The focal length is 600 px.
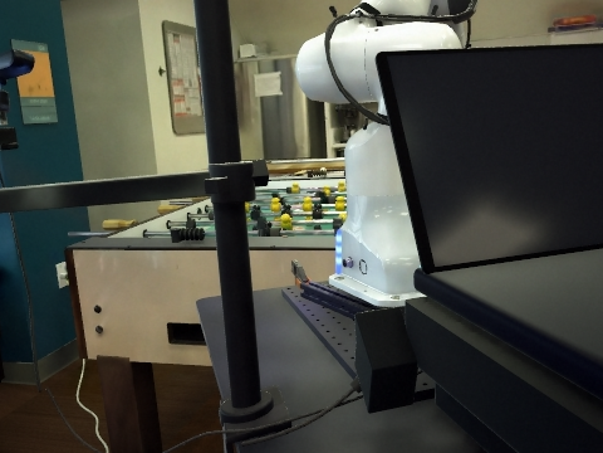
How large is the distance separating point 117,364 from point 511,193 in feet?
4.01

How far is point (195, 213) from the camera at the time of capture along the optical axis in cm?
216.5

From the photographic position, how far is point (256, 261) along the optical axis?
1.37 metres

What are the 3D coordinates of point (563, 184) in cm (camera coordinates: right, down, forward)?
(27.4, -4.4, 62.0)

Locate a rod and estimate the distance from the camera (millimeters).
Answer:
(285,220), 1830 millimeters

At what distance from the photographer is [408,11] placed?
36.87 inches

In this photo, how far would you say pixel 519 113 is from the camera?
2.068 feet

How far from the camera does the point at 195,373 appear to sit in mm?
2766

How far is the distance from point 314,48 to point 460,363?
0.57 metres

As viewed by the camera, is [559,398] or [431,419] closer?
[559,398]

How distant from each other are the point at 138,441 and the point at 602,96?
1.40 m

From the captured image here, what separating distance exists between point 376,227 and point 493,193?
0.971 feet

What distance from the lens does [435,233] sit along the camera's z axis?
57.4 cm

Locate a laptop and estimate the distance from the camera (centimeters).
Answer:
[567,160], 62.8 centimeters

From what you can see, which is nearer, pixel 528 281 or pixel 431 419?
pixel 528 281

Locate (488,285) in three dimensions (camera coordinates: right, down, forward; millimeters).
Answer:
(162, 51, 516)

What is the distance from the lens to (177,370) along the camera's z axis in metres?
2.81

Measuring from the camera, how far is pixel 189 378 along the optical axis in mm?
2717

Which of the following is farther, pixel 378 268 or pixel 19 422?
pixel 19 422
